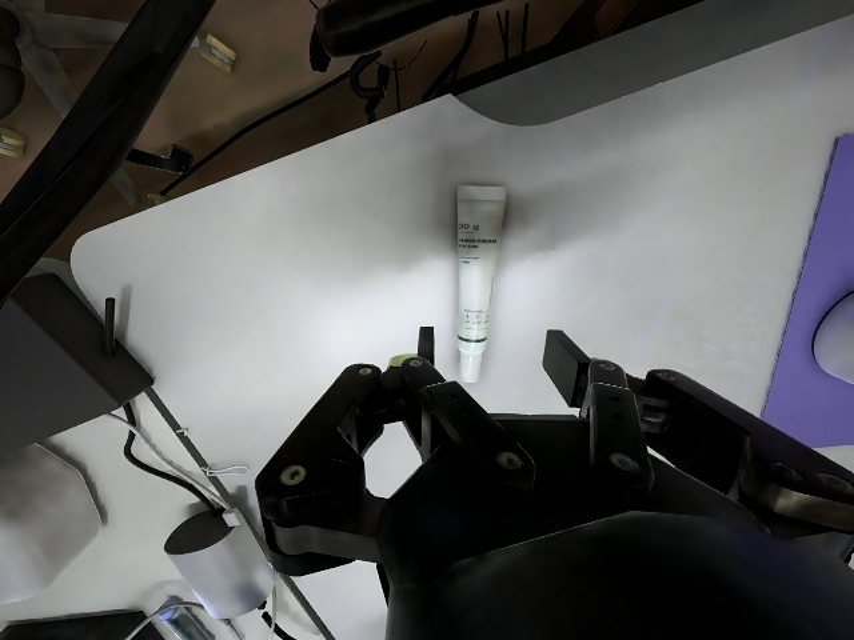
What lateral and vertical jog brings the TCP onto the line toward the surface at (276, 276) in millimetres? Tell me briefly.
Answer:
147 millimetres left and 14 millimetres up in the gripper frame.
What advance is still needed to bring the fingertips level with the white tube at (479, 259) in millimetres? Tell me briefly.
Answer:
69 millimetres ahead.
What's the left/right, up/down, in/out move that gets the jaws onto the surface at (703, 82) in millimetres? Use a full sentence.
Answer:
139 millimetres right, 138 millimetres up and 86 millimetres forward to get there.
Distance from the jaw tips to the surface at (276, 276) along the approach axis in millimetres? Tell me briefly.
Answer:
Looks like 86 millimetres.
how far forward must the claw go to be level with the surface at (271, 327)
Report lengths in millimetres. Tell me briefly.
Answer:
Roughly 86 millimetres.
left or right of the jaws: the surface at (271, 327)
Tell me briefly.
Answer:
Hmm, left.
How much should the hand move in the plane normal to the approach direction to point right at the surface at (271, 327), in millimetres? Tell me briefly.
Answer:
Move the gripper 158 millimetres left and 27 millimetres down.
